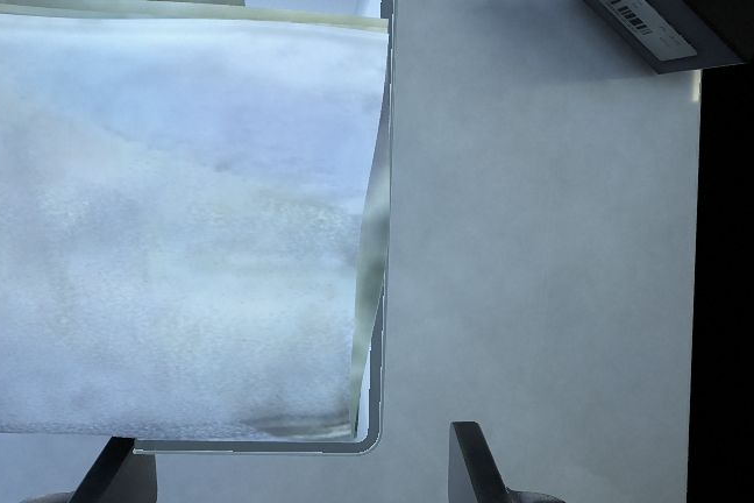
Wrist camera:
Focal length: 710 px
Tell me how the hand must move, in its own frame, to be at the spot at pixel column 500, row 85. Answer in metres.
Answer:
right: 0.076 m, up: 0.086 m, forward: 0.150 m
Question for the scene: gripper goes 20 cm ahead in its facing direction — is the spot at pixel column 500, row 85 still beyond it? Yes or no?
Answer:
no
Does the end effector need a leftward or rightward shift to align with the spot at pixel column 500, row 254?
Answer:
right
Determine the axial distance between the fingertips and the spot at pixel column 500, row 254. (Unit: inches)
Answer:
5.8 in
